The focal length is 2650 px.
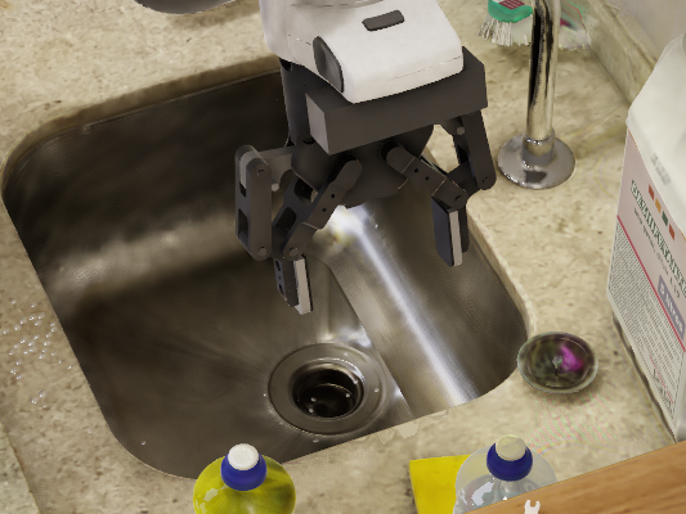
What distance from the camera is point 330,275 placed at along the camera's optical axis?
213.8 centimetres

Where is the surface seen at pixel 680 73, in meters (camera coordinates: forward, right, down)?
(1.704, 0.216, -0.118)

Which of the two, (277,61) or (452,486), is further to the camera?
(277,61)

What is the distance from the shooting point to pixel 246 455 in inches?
60.23

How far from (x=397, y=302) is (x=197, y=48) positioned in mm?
256

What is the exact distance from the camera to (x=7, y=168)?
1.996m

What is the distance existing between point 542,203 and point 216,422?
307 mm

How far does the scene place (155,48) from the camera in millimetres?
2068

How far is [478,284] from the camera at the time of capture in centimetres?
197.7

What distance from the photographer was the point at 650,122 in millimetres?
1707

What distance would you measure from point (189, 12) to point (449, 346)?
0.768m

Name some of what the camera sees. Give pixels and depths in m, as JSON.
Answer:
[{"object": "sink drain strainer", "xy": [541, 364], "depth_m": 1.857}, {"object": "chrome faucet", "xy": [539, 167], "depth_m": 1.976}]

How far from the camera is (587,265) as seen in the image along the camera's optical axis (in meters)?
1.921

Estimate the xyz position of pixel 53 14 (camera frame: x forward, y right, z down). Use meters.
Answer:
(2.092, -0.229, -0.192)

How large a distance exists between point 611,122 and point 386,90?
70.4cm

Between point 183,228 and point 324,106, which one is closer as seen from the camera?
point 324,106

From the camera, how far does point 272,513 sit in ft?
5.056

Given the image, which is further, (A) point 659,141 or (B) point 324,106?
(A) point 659,141
